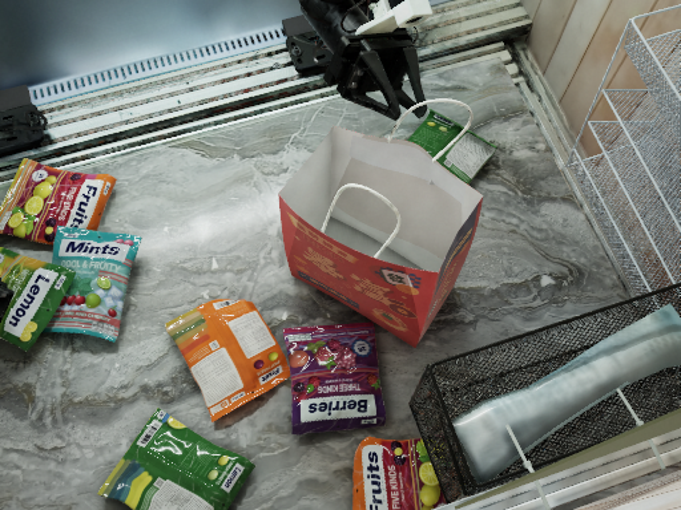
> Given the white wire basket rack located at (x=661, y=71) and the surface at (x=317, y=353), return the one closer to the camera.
the white wire basket rack located at (x=661, y=71)
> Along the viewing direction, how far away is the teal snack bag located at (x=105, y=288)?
around 108.3 cm
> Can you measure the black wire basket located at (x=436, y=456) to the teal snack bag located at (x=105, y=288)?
around 55.0 cm
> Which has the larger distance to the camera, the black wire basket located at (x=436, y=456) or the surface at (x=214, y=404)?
the surface at (x=214, y=404)
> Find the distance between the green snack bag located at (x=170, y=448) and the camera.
around 100.3 cm
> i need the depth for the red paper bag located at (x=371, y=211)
around 106.5 cm
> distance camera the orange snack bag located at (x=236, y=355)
around 105.5 cm
